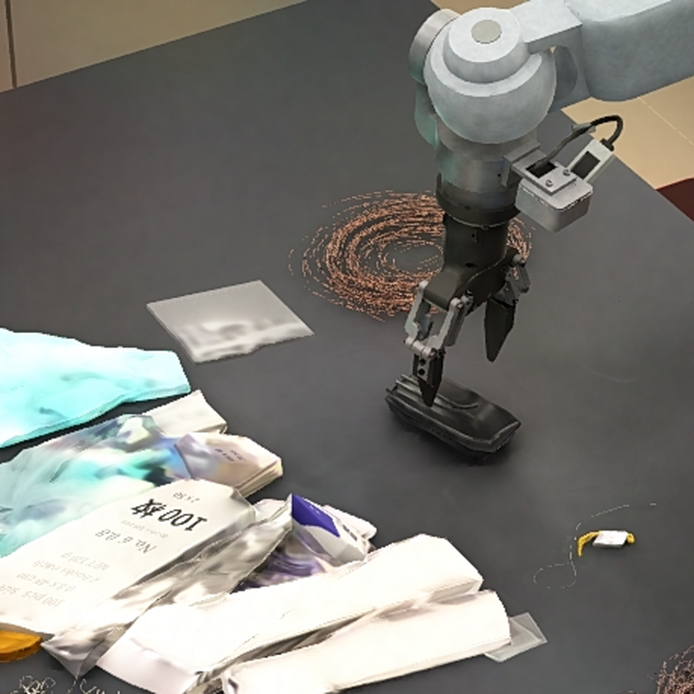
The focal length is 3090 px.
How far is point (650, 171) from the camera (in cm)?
416.2
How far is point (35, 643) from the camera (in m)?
2.28
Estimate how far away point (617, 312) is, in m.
2.62
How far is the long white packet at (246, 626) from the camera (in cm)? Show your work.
Actual size ≈ 28.0 cm
Endpoints: (113, 675), (458, 550)
Apparent size = √((458 - 113)² + (675 - 550)²) = 367 px
Distance from the camera = focal length × actual size / apparent size = 3090 × 28.0 / 367 = 235.7 cm
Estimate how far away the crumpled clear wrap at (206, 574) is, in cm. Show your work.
Actual size ≈ 21.4 cm
Endpoints: (56, 659), (294, 526)
Apparent size = √((294 - 56)² + (659 - 526)²) = 273 px
Distance from the camera = focal length × actual size / apparent size = 3090 × 21.4 / 273 = 242.2 cm
